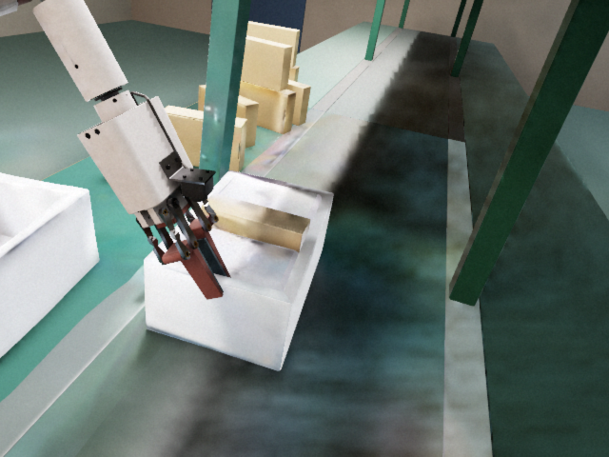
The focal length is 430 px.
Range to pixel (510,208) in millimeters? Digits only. 566
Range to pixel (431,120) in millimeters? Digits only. 1463
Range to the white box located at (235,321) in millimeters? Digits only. 473
